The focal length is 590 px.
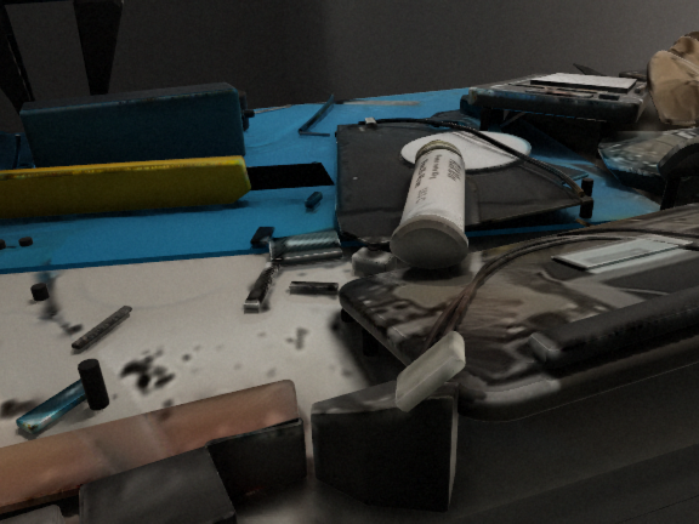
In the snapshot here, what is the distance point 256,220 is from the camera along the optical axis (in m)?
0.224

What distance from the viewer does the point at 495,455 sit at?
0.378 ft

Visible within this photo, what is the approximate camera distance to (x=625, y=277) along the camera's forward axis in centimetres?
14.3

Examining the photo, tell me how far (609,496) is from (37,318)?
0.153 m

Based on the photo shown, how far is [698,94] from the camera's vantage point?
0.991 feet

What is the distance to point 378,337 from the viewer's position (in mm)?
134

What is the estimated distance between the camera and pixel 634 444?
0.116 metres

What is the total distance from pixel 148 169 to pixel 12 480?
5.58 inches

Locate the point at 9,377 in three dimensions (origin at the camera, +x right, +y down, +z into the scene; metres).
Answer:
(-0.082, 0.028, 0.146)

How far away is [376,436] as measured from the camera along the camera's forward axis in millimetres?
97

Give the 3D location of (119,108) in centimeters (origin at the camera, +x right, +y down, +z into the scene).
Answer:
(-10.1, -6.8, 26.4)

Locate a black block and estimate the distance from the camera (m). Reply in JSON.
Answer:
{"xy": [363, 462], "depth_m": 0.101}

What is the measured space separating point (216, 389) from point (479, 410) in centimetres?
6.6

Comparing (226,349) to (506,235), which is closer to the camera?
(226,349)

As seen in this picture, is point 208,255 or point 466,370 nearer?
point 466,370

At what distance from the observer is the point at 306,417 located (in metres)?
0.128

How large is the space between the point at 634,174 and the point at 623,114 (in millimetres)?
42

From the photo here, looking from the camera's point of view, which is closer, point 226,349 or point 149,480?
point 149,480
